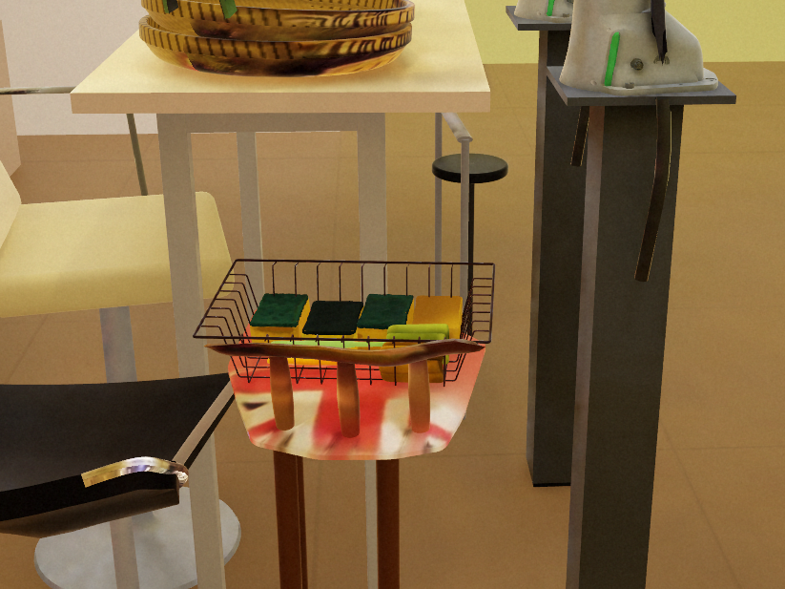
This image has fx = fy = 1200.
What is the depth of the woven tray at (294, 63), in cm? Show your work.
Real span ≈ 37.9 cm
Edge pixels: (145, 44), (401, 52)
Apparent span = sqrt((401 - 145)^2 + (52 - 44)^2) = 256 px
Distance = focal length * real span / apparent span = 1200 * 37.9 / 256 = 177.7 cm
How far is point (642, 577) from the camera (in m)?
2.012
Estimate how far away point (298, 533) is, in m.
1.679
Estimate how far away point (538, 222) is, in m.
2.398
